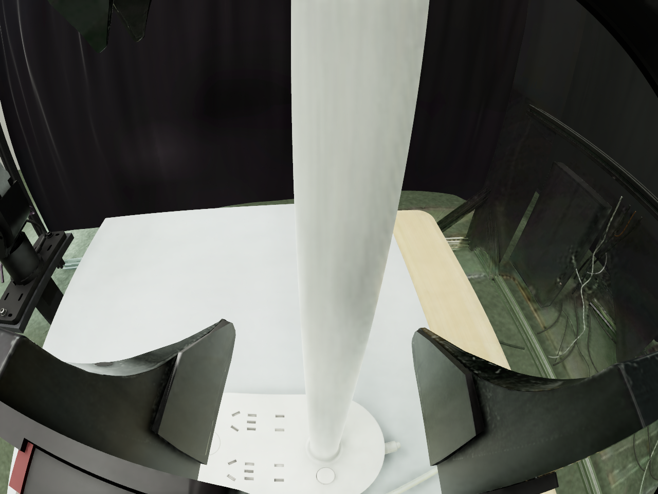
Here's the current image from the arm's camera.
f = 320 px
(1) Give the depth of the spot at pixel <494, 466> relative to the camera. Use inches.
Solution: 2.5
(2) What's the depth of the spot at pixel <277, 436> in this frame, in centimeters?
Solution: 22.1
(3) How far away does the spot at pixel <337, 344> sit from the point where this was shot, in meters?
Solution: 0.082
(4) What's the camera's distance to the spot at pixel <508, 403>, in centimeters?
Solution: 6.3
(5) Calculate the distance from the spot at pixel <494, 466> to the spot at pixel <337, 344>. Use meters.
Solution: 0.057
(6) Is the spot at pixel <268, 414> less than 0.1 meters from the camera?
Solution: No.
